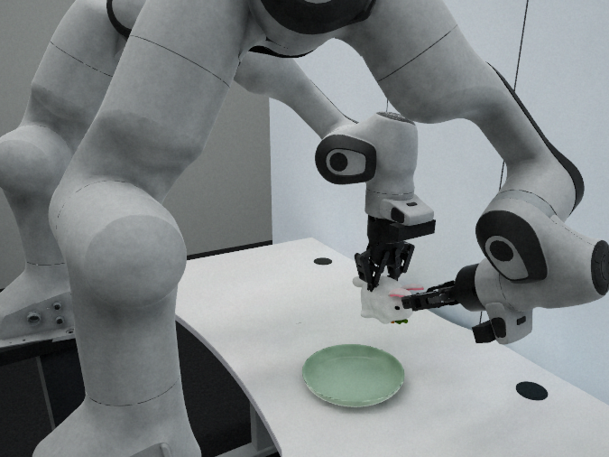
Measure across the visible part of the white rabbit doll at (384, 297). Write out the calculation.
Physical size ≈ 8.8 cm
Opposite edges: (379, 321), (389, 277)
Size in pixels = √((389 − 379)² + (321 − 277)²) = 45 px
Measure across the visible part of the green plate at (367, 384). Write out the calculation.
Physical size ≈ 20.2 cm
Opposite edges: (302, 375), (405, 375)
Size in pixels = 405 − 302 = 103 px
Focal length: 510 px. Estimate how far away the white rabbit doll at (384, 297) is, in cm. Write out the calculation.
Distance from the camera = focal length × physical size ÷ size in pixels = 510 × 8.8 ÷ 45 = 99.7 cm
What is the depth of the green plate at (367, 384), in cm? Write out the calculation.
Distance from the camera = focal length × physical size ÷ size in pixels = 510 × 20.2 ÷ 103 = 100.0 cm
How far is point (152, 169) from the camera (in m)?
0.57
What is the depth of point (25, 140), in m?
0.82
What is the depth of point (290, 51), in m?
0.58
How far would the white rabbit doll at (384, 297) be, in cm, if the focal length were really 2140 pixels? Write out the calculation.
Distance from the camera = focal length × physical size ÷ size in pixels = 2140 × 8.8 ÷ 45 = 418.5 cm
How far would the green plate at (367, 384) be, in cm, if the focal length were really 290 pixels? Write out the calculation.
Distance from the camera = focal length × physical size ÷ size in pixels = 290 × 20.2 ÷ 103 = 56.9 cm
